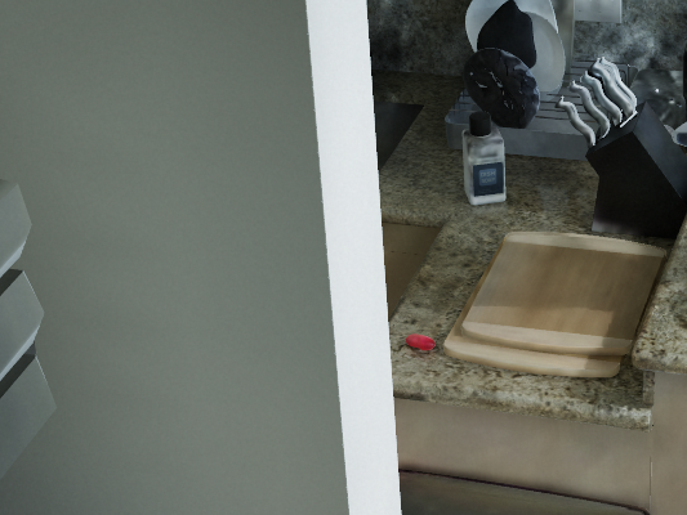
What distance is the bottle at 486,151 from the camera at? 374 cm.
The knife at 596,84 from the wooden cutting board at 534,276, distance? approx 38 cm
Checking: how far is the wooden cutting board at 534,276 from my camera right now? It's about 349 cm away.
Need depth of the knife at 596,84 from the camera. The knife at 596,84 sits about 358 cm away.
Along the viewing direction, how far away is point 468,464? Approximately 336 cm.
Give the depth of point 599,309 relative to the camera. About 337 cm from the camera.
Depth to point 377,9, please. Approximately 430 cm.
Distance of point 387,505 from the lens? Roughly 183 cm.
